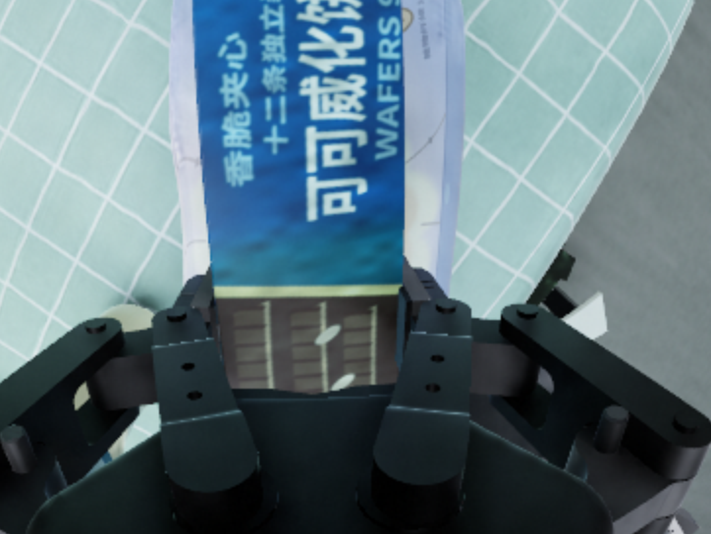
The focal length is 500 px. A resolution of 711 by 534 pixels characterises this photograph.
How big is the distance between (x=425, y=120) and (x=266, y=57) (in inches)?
3.04

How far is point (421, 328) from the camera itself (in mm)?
107

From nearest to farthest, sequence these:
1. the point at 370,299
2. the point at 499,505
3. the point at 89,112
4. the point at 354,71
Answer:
1. the point at 499,505
2. the point at 354,71
3. the point at 370,299
4. the point at 89,112

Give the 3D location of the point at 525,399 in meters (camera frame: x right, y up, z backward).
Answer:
(0.041, -0.032, -0.114)

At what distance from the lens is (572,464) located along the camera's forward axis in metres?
0.081

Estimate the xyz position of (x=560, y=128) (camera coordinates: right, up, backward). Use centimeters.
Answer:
(12.3, 7.9, -27.4)

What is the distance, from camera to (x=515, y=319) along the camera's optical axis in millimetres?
110

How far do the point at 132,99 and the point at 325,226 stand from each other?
0.187 metres

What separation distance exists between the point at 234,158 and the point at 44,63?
0.211 m

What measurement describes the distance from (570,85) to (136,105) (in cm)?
24.8

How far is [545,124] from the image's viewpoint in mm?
272

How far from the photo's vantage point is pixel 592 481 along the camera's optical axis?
7.2 cm

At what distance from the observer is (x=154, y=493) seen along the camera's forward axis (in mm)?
62

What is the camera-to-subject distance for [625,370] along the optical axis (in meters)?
0.088

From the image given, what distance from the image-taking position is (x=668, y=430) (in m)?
0.070

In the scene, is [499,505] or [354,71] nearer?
[499,505]

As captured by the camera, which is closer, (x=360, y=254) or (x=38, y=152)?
(x=360, y=254)

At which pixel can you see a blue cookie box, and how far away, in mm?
[303,79], 105 mm
